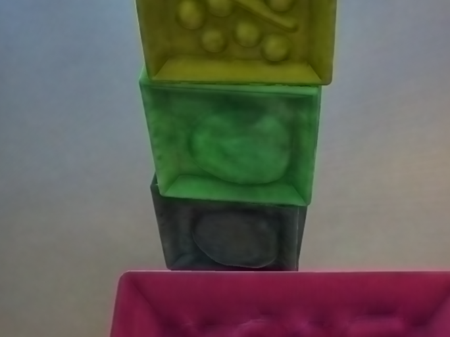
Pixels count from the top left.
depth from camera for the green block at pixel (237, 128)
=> around 231 mm
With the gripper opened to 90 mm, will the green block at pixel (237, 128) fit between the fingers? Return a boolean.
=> true
